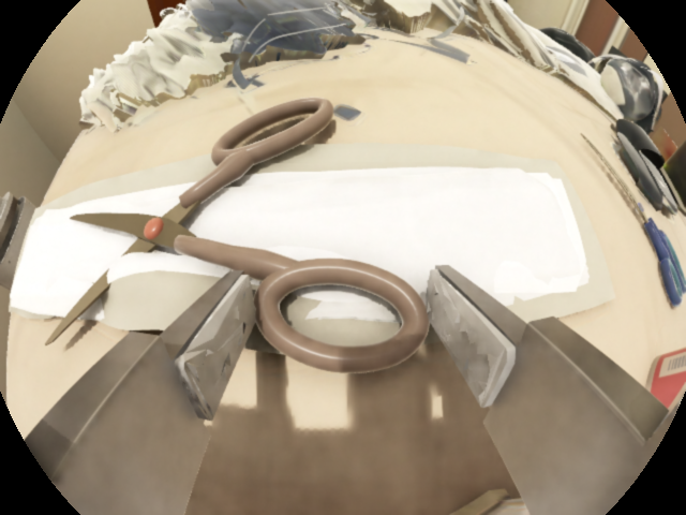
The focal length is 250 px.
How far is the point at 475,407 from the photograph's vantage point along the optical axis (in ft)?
0.240

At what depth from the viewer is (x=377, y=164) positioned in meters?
0.116

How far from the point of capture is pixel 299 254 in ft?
0.297

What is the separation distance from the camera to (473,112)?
5.98 inches

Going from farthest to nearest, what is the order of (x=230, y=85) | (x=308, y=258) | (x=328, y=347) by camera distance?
(x=230, y=85)
(x=308, y=258)
(x=328, y=347)

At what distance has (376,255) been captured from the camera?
9.2 cm

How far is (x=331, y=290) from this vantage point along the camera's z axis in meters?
0.085

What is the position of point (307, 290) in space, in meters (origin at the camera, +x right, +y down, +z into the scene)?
(-0.012, 0.011, 0.084)

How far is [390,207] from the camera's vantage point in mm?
98

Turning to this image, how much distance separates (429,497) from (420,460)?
0.018 metres

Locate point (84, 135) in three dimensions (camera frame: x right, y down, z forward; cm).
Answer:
(-29.1, -13.7, 15.2)

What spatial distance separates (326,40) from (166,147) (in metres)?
0.167

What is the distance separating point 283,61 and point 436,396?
26.6cm

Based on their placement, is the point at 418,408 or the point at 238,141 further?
the point at 238,141

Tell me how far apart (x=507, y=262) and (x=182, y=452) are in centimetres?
12.0

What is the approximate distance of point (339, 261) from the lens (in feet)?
0.251

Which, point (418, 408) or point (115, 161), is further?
point (115, 161)
